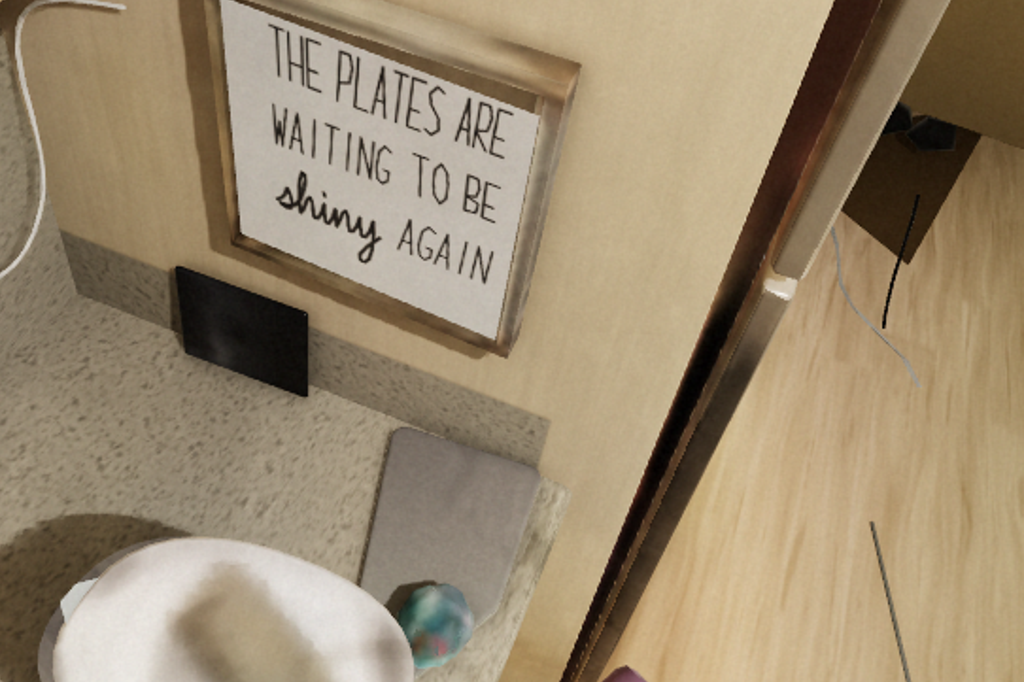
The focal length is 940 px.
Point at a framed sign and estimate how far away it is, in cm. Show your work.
Pixel: (435, 240)
Endpoints: (215, 106), (547, 212)
Span in pixels = √((547 − 215)² + (212 − 106)²) = 349 px
True span ≈ 28.8 cm
Depth = focal length × true span ÷ span in pixels = 940 × 28.8 ÷ 349 = 77.6 cm
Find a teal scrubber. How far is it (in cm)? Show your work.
Pixel: (439, 620)
Endpoints: (421, 587), (451, 659)
Span in pixels = √((451 − 421)² + (659 − 587)²) = 78 px
True span ≈ 6.9 cm
Depth = focal length × true span ÷ span in pixels = 940 × 6.9 ÷ 78 = 83.2 cm
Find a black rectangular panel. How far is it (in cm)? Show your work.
Pixel: (263, 333)
Endpoints: (179, 308), (307, 355)
Span in pixels = √((307 − 179)² + (355 − 308)²) = 136 px
True span ≈ 14.5 cm
Depth = focal length × true span ÷ span in pixels = 940 × 14.5 ÷ 136 = 100.2 cm
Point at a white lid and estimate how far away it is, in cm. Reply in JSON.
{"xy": [169, 618], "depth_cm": 58.4}
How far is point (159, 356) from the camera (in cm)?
103.2
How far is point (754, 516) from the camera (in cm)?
210.1
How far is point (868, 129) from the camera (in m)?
0.684
